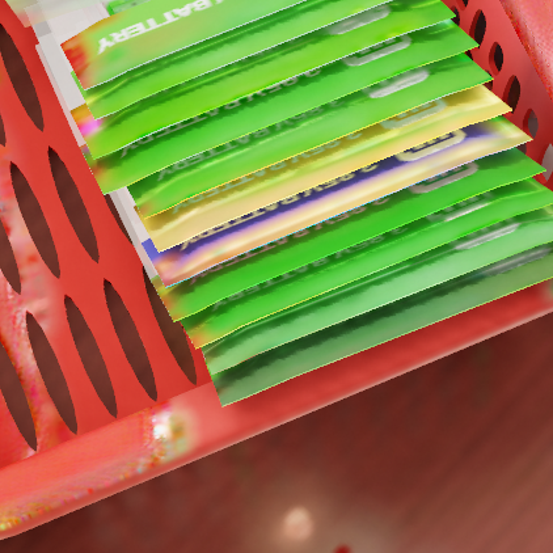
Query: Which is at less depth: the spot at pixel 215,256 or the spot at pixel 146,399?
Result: the spot at pixel 215,256
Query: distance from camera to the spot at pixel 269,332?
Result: around 450 mm
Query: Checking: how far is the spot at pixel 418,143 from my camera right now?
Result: around 470 mm
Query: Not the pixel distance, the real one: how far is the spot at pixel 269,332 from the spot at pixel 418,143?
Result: around 59 mm
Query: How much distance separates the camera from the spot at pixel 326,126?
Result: around 479 mm
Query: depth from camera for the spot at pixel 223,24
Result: around 496 mm
